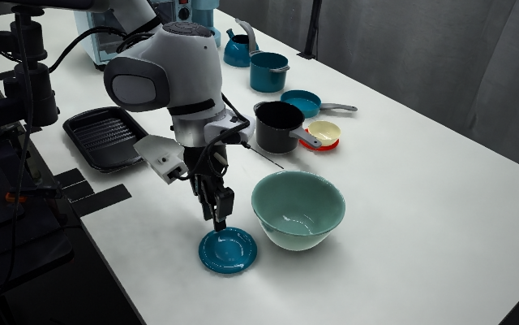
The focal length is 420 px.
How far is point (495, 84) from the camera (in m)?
1.158
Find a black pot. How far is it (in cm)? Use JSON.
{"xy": [274, 136], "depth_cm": 95.8}
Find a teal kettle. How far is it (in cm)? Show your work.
Location: (233, 47)
Opposite edges: (239, 67), (245, 22)
Size in the image = √((245 - 239)² + (67 - 22)²) = 45 px
Physical size ≈ 14.0 cm
Depth = focal length × physical size / size in the image = 420 × 14.0 / 45 = 130.7 cm
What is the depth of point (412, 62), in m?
1.356
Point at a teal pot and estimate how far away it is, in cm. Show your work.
Location: (263, 68)
Opposite edges: (249, 71), (286, 71)
Size in the image = 286 - 249 = 37 px
Physical size ≈ 10.7 cm
Depth = focal length × physical size / size in the image = 420 × 10.7 / 37 = 121.5 cm
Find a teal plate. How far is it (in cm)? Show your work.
Location: (233, 253)
Opposite edges: (198, 250), (257, 250)
Size in the image = 257 - 198 = 59 px
Physical size ≈ 10.4 cm
Depth = focal length × physical size / size in the image = 420 × 10.4 / 59 = 74.0 cm
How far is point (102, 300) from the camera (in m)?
1.536
